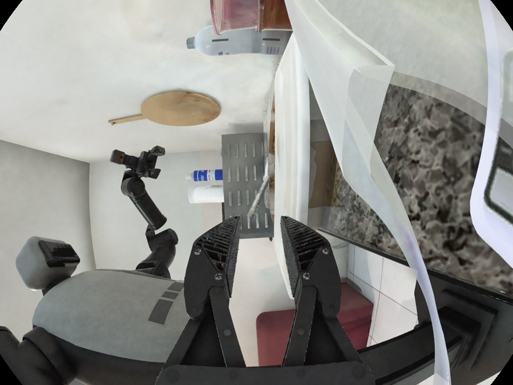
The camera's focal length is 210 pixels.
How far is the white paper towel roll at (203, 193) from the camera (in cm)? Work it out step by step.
True size ≈ 20.7 cm
Edge pixels: (187, 194), (223, 193)
Size in the image = √((223 - 187)² + (194 - 193)²) = 36 px
Distance = focal length · true size / size in the image = 210 · 20.7 / 36 = 120.8 cm
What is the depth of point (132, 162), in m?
0.662
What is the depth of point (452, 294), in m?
0.407
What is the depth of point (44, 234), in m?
1.056
